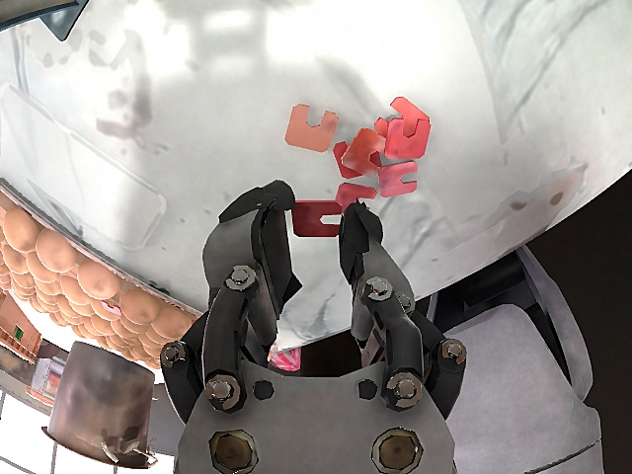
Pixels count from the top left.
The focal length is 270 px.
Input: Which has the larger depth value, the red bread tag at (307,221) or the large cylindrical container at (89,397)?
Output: large cylindrical container
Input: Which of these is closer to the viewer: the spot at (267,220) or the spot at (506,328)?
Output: spot at (267,220)
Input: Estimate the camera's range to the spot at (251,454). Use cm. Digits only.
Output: 4.9
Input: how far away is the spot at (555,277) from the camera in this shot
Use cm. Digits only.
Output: 66.6
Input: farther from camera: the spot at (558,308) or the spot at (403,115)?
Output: spot at (558,308)
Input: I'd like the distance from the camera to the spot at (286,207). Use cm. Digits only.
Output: 8.9
